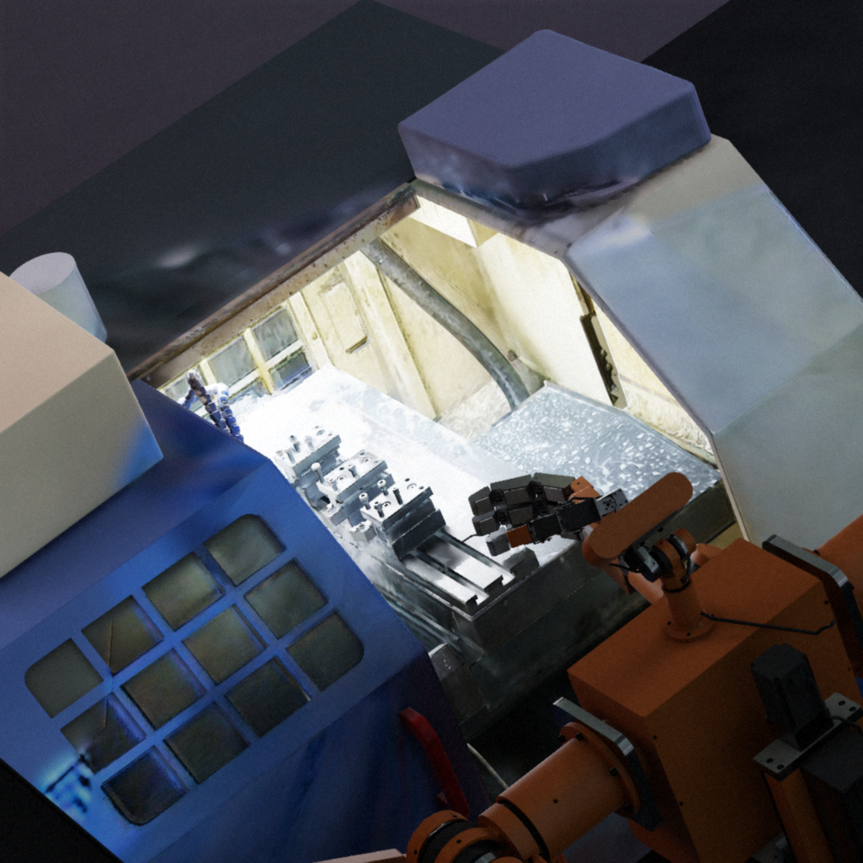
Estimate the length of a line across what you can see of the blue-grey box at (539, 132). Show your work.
Actual span ≈ 37.2 cm
Edge pixels: (438, 187), (656, 69)
Apparent span = √((656 − 438)² + (187 − 69)²) = 248 px
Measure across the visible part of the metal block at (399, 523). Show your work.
Actual span ≈ 9.6 cm
Edge pixels: (378, 495), (416, 546)
Apparent span = √((416 − 378)² + (546 − 495)²) = 64 px
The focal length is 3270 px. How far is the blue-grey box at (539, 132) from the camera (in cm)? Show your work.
Depth = focal length × actual span / apparent span = 3270 × 37.2 / 248 = 490.5 cm
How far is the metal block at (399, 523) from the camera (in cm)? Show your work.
Depth = focal length × actual span / apparent span = 3270 × 9.6 / 64 = 490.5 cm
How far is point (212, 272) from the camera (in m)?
4.906
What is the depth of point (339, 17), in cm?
545.0
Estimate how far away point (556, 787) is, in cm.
397.3
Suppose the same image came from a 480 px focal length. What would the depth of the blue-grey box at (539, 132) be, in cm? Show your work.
Depth = focal length × actual span / apparent span = 480 × 37.2 / 248 = 72.0 cm
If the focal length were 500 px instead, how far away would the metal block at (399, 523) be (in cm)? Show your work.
Depth = focal length × actual span / apparent span = 500 × 9.6 / 64 = 75.0 cm
